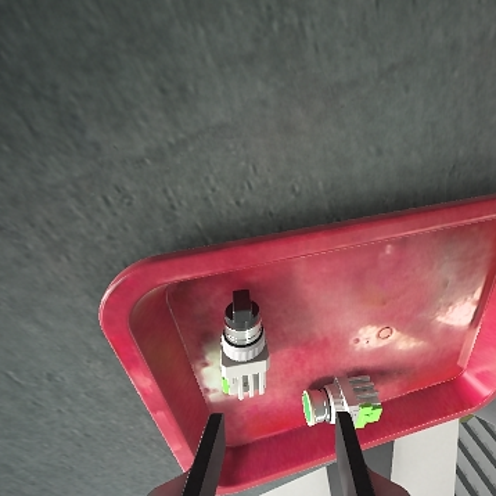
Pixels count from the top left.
Estimate the sideways and vertical offset of pixel column 173, row 299 from the gripper's line of sight.
0.070 m to the left and 0.040 m up
Measure how far the white switch near column 238, row 322 sits above or below the gripper's centerline in the wrist view.
0.033 m up
Robot: what's my move to pixel column 316, row 220 in my own frame, on all axes?
0.023 m to the right, 0.091 m up and 0.059 m forward
Tell me the along-axis distance from the gripper's tips to the white switch near column 238, row 322.
About 0.034 m
left or right to line up w/ the white switch near column 238, row 322?
Left
